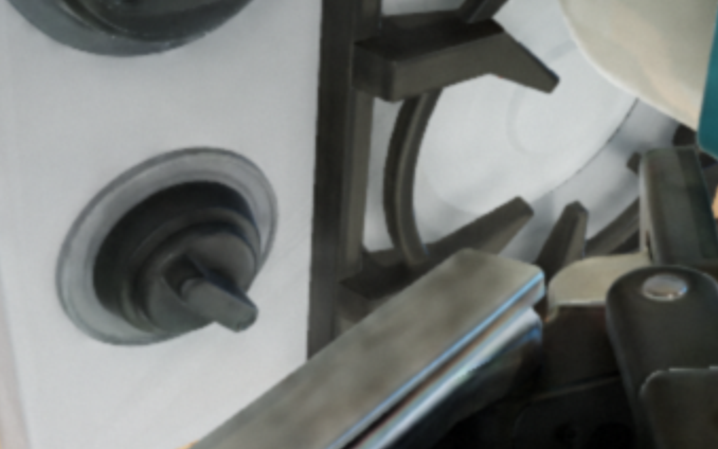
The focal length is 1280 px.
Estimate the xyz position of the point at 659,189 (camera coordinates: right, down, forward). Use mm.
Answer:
(35, -4, 149)

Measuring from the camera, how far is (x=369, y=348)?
11.0 centimetres

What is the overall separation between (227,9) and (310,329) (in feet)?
0.35

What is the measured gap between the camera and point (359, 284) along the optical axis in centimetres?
30.0

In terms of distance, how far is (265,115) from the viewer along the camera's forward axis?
272 millimetres

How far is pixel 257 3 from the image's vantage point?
254mm

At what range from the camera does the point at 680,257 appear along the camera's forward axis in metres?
0.13

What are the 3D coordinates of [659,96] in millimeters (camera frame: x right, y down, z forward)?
(50, -21, 209)

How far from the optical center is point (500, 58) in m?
0.27

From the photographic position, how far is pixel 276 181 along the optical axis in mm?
285

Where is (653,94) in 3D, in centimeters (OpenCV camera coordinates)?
(4.9, -2.2, 21.1)

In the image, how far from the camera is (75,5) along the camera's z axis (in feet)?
0.72

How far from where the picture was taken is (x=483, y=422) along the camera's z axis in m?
0.12
